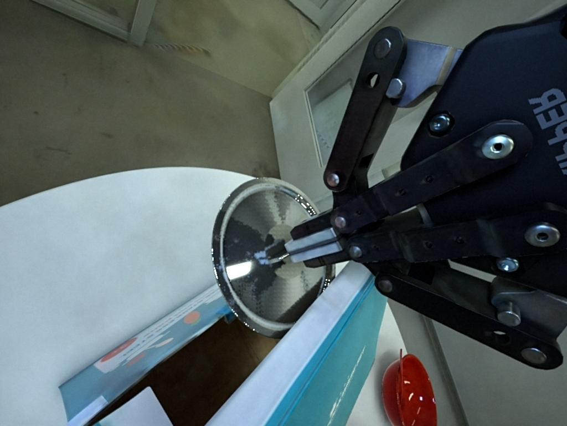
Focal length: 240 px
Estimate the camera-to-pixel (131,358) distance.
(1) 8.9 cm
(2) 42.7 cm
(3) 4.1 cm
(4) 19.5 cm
(4) 19.5 cm
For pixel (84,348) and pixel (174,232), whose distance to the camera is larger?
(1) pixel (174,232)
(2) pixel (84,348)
(1) pixel (174,232)
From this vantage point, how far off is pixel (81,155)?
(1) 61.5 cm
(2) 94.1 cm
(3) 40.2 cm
(2) 94.1 cm
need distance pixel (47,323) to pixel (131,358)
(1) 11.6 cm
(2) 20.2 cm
(1) 11.6 cm
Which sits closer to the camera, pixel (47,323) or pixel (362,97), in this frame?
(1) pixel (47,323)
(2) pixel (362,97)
(2) pixel (362,97)
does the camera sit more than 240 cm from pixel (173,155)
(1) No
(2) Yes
(1) No
